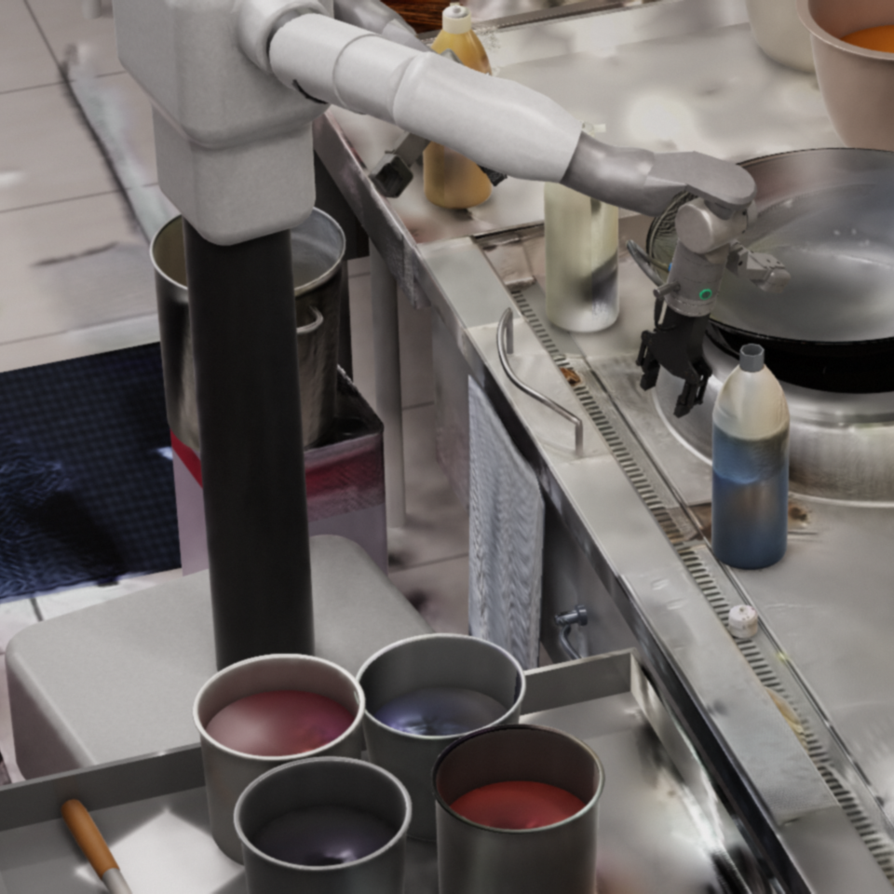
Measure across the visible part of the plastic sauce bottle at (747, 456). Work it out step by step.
Real size ≈ 8.6 cm
Edge pixels: (712, 456), (788, 457)
Size in pixels = √((788 − 712)² + (457 − 456)²) = 76 px
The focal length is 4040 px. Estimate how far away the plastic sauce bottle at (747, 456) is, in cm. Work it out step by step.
Distance = focal length × real size ÷ size in pixels = 4040 × 8.6 ÷ 76 = 457.2 cm
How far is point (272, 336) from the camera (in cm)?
491.3
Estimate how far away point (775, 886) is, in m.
4.083
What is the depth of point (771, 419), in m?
4.522
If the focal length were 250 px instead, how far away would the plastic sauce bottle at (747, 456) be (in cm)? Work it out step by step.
Distance = focal length × real size ÷ size in pixels = 250 × 8.6 ÷ 76 = 28.3 cm
